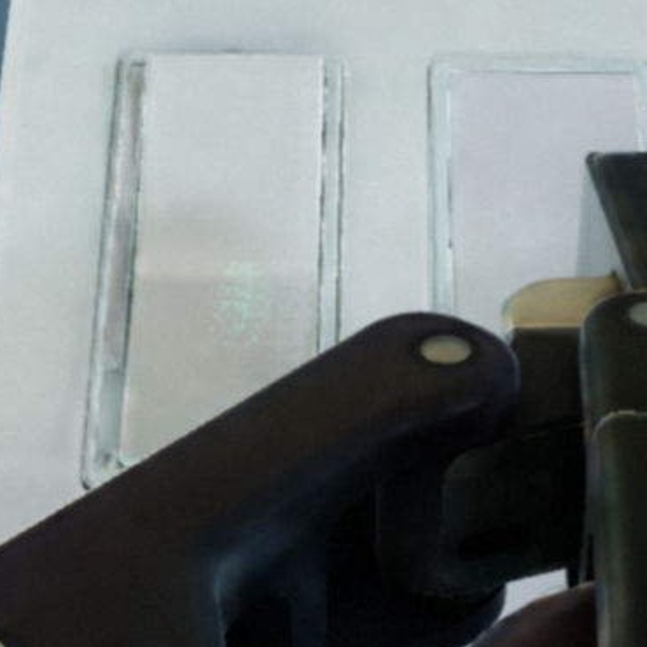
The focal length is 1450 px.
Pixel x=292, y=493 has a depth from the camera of 0.10 metres.
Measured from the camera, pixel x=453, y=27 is 0.22 metres away.
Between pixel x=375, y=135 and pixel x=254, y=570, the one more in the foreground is pixel x=254, y=570.
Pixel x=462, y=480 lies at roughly 0.12 metres from the camera.
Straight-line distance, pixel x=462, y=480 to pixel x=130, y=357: 0.09 metres.
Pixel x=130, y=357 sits 0.20 metres from the camera.
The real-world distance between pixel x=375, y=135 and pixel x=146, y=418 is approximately 0.05 metres.
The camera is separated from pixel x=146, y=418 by 0.19 metres.
